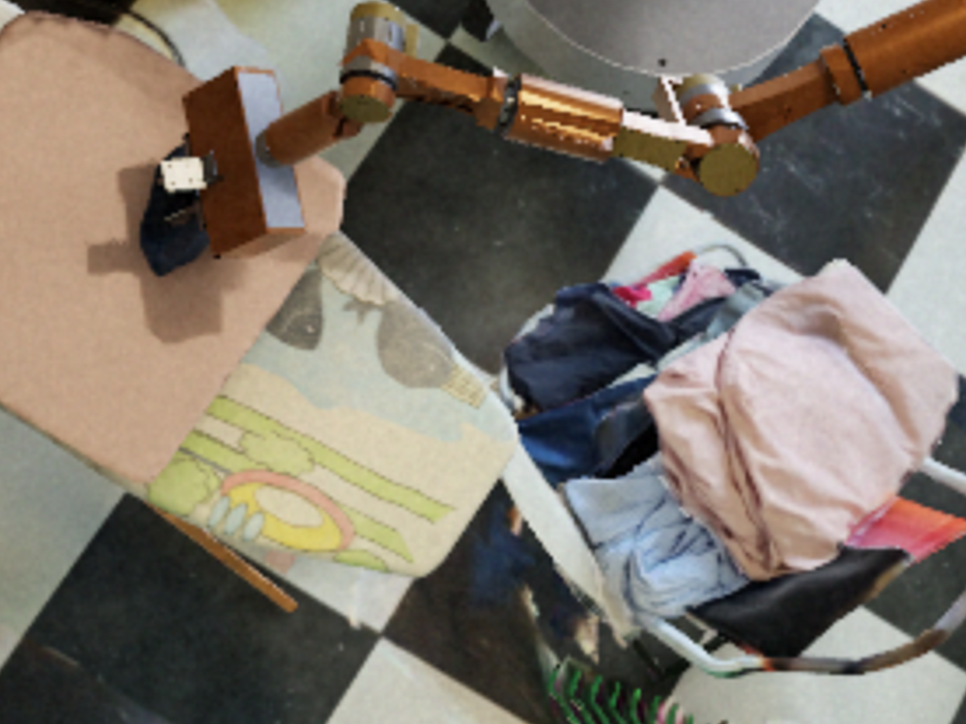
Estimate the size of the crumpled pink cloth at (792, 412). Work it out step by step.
Real size ≈ 29.6 cm
Endpoints: (717, 337), (883, 503)
Size in pixels = √((883 − 717)² + (503 − 337)²) = 235 px
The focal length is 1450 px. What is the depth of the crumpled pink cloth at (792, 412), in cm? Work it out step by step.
Depth = focal length × real size / size in pixels = 1450 × 29.6 / 235 = 182.6 cm
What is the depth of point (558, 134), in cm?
127.5
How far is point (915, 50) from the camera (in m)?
1.36
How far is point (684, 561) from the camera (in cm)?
177.2
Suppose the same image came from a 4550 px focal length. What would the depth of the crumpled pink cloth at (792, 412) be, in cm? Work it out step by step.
Depth = focal length × real size / size in pixels = 4550 × 29.6 / 235 = 573.1 cm
